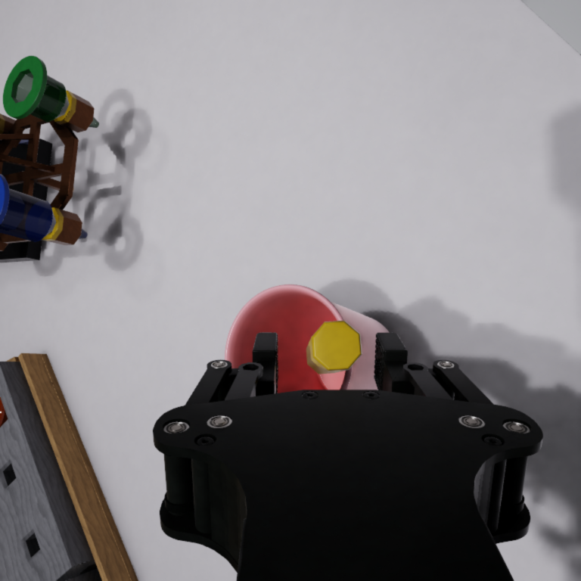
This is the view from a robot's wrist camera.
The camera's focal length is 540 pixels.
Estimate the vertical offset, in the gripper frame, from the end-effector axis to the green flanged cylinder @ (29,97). up 3.9 in
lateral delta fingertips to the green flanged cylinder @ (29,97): left 7.4 in
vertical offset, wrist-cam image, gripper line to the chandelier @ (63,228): up 0.5 in
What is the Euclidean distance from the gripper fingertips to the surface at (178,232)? approx. 9.6 in
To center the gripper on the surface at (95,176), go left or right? left
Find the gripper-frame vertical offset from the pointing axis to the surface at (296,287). up 0.4 in
